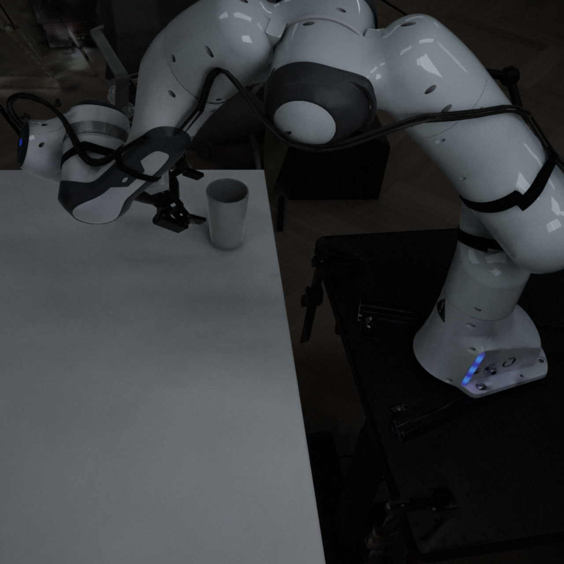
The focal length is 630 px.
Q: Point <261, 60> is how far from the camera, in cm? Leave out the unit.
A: 69
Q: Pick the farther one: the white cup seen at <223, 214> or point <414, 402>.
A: white cup seen at <223, 214>
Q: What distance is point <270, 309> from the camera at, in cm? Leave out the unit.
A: 120
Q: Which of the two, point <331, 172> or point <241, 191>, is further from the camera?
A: point <331, 172>
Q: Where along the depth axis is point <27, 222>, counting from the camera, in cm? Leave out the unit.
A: 133
